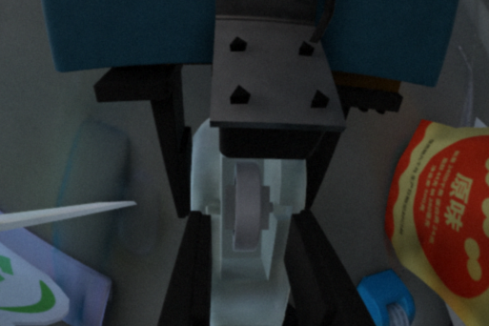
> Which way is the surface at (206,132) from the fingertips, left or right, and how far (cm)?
Roughly 1.6 cm left.
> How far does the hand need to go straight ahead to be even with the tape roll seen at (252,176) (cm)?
Roughly 1.6 cm.
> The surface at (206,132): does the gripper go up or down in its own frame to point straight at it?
It's up in the gripper's frame.
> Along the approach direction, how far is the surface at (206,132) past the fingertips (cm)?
3.3 cm.
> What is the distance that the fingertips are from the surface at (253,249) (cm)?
About 1.4 cm straight-line.
